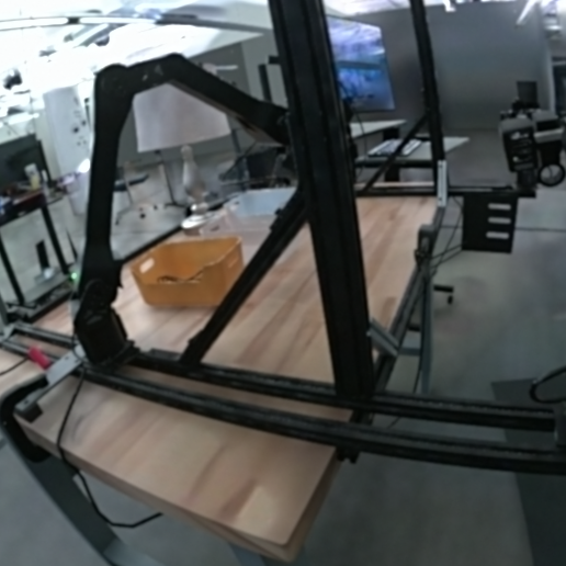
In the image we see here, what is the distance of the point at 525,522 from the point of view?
37.18 inches

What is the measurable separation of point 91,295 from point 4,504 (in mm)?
1520

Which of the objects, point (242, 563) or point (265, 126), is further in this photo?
point (265, 126)

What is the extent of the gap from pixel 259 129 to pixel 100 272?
0.295 metres

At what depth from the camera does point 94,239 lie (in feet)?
1.635

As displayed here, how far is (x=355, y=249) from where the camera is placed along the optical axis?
1.132 feet

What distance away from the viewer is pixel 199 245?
82.0cm

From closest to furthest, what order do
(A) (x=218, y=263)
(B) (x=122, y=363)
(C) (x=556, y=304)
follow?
(B) (x=122, y=363) < (A) (x=218, y=263) < (C) (x=556, y=304)

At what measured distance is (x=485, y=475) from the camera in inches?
45.34

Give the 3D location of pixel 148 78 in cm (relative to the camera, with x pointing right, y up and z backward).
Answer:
(-16.5, 25.1, -45.2)

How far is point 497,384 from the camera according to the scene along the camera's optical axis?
150.8 centimetres

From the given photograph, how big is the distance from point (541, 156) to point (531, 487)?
1.150m

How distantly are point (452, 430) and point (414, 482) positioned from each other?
27.5 centimetres

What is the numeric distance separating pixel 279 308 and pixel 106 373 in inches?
11.33

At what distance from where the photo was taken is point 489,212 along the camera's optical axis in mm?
1047

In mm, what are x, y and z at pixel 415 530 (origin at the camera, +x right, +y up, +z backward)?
(390, -732, -1041)

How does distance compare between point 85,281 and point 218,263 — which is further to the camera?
point 218,263

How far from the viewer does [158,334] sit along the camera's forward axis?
26.18 inches

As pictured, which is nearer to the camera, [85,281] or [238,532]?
[238,532]

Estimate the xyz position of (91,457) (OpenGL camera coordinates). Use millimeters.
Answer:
(-222, -201, -417)

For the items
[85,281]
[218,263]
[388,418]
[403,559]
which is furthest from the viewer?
[388,418]

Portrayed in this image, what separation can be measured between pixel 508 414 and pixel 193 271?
2.164ft

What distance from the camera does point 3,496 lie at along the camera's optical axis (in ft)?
4.391
